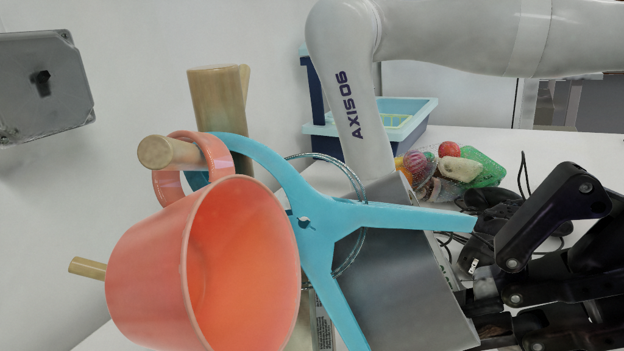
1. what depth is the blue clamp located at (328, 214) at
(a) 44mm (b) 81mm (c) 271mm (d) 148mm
(d)
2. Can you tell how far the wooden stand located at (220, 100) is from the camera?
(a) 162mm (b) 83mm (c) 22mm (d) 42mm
(a)
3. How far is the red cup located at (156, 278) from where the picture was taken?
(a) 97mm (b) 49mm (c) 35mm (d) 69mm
(a)
